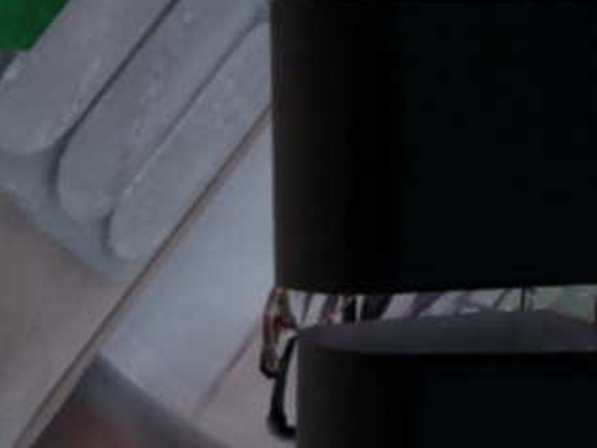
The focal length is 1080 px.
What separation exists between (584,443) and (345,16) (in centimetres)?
3.9

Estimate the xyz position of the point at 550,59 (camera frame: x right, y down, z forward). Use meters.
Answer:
(0.020, -0.013, 0.086)

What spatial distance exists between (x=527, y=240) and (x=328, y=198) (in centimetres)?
1.6

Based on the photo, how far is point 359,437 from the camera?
0.290 ft

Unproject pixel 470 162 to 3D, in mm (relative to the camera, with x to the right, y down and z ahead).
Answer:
(14, -5, 86)

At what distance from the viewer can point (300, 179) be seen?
8.8 cm

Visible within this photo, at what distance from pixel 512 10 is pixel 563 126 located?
10mm

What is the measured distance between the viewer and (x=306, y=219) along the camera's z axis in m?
0.088

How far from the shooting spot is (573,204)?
0.288ft

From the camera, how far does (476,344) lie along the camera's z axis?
0.092 metres

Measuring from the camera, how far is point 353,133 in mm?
86

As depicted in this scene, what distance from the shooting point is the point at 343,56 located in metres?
0.086

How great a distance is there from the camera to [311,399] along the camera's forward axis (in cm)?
9.1

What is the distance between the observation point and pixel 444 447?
0.284ft

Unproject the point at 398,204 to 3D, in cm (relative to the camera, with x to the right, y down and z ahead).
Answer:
(0.8, -0.2, 8.5)
